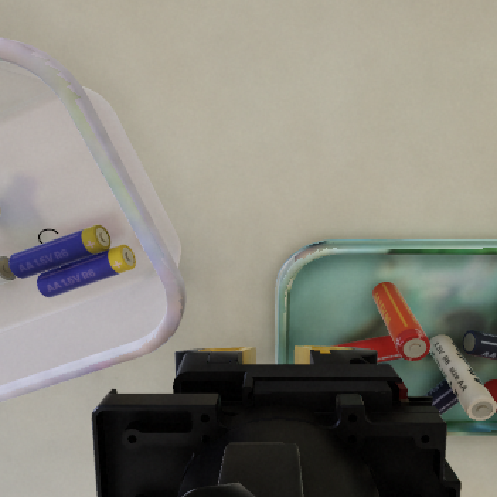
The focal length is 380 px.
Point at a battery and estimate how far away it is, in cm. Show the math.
Location: (24, 264)
Edges: (10, 269), (108, 234)
Span in pixels = sqrt((108 - 10)**2 + (269 - 234)**2) = 104 px
Physical span ~ 5.1 cm
Depth = focal length * physical span / span in pixels = 380 * 5.1 / 104 = 18.6 cm
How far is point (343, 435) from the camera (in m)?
0.103
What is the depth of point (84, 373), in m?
0.155
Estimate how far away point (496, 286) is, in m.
0.199
